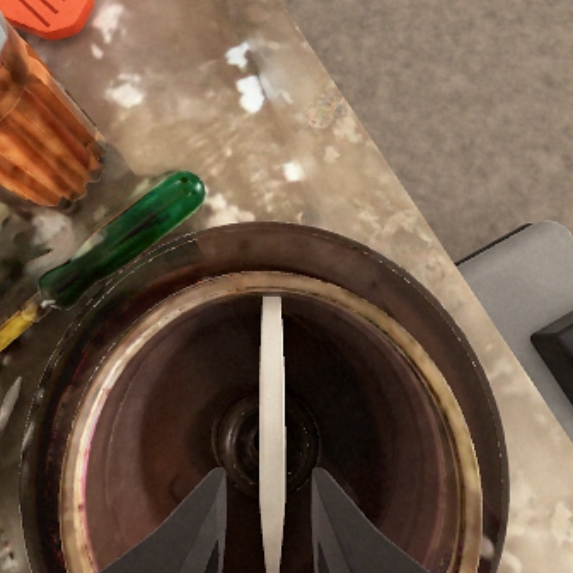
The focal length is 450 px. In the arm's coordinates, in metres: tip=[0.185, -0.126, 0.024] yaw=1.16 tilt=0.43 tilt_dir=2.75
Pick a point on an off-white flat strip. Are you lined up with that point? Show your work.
Off-white flat strip: pixel (266, 486)
Where the gripper would land: (273, 433)
Error right in the image: about -0.003 m
Error up in the image: about -0.021 m
Image right, in the arm's axes = (cos(yaw), sin(yaw)) = (cos(1.16), sin(1.16)) = (0.399, 0.917)
Image up, in the arm's axes = (-sin(yaw), cos(yaw)) = (-0.917, 0.399)
Move = error right * image right + error up * image up = -0.003 * (0.399, 0.917) + (-0.021) * (-0.917, 0.399) = (0.018, -0.011) m
Goal = tip + move = (0.185, -0.126) + (0.018, -0.011) = (0.203, -0.137) m
Distance to move = sqrt(0.018^2 + (-0.011)^2) = 0.021 m
Lined up (within 0.02 m)? 0.021 >= 0.02, so no
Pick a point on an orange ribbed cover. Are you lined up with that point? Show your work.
Orange ribbed cover: pixel (34, 2)
Where the gripper would land: (273, 433)
Error right in the image: about -0.138 m
Error up in the image: about 0.230 m
Image right, in the arm's axes = (cos(yaw), sin(yaw)) = (cos(1.16), sin(1.16)) = (0.399, 0.917)
Image up, in the arm's axes = (-sin(yaw), cos(yaw)) = (-0.917, 0.399)
Move = error right * image right + error up * image up = -0.138 * (0.399, 0.917) + 0.230 * (-0.917, 0.399) = (-0.266, -0.035) m
Goal = tip + move = (0.185, -0.126) + (-0.266, -0.035) = (-0.081, -0.161) m
Distance to move = sqrt((-0.266)^2 + (-0.035)^2) = 0.268 m
Lined up (within 0.02 m)? 0.268 >= 0.02, so no
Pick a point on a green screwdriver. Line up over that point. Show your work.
Green screwdriver: pixel (152, 210)
Where the gripper would land: (273, 433)
Error right in the image: about -0.058 m
Error up in the image: about 0.099 m
Image right, in the arm's axes = (cos(yaw), sin(yaw)) = (cos(1.16), sin(1.16)) = (0.399, 0.917)
Image up, in the arm's axes = (-sin(yaw), cos(yaw)) = (-0.917, 0.399)
Move = error right * image right + error up * image up = -0.058 * (0.399, 0.917) + 0.099 * (-0.917, 0.399) = (-0.114, -0.014) m
Goal = tip + move = (0.185, -0.126) + (-0.114, -0.014) = (0.071, -0.140) m
Distance to move = sqrt((-0.114)^2 + (-0.014)^2) = 0.115 m
Lined up to begin with (within 0.02 m)? 0.115 >= 0.02, so no
